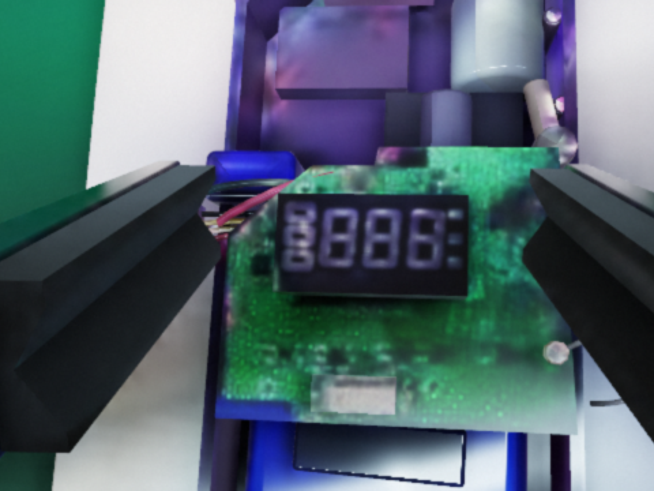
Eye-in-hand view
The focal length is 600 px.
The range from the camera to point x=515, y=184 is 14.6 centimetres.
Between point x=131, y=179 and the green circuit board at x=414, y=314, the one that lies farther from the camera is the green circuit board at x=414, y=314.
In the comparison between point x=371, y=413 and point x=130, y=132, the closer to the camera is point x=371, y=413.
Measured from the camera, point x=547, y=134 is 15.4 centimetres away.
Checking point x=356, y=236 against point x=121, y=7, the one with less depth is point x=356, y=236.
